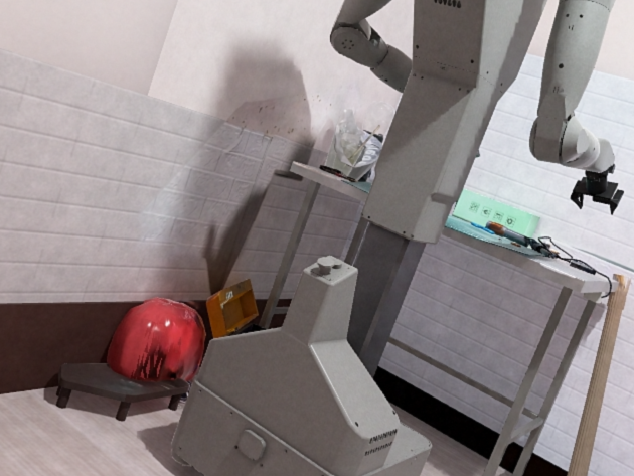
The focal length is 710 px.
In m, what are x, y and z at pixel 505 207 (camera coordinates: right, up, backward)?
(0.680, 0.109, -2.559)

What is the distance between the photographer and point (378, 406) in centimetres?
164.7

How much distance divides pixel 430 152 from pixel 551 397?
118.2 centimetres

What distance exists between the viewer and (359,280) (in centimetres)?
180.9

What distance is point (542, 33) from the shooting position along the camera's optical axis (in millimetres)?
2646

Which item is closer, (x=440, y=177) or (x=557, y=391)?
(x=440, y=177)

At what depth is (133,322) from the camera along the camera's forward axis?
6.672ft

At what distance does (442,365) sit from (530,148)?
1.240 metres

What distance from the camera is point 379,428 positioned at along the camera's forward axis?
159.1 cm

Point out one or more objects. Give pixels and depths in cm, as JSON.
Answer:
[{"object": "red dome", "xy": [161, 326], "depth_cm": 204.9}, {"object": "green cutting mat", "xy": [469, 231], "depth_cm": 207.1}, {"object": "translucent container", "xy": [352, 151], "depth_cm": 249.6}]

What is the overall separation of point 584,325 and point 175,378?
136.2 centimetres

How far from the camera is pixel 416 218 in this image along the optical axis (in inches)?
67.61

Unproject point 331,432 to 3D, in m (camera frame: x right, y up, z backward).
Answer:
(0.032, -0.421, -1.541)

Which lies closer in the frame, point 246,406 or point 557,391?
point 246,406

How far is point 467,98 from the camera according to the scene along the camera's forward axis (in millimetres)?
1667

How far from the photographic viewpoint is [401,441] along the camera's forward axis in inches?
72.97

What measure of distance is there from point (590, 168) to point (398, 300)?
61.3cm

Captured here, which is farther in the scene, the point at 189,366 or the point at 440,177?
the point at 189,366
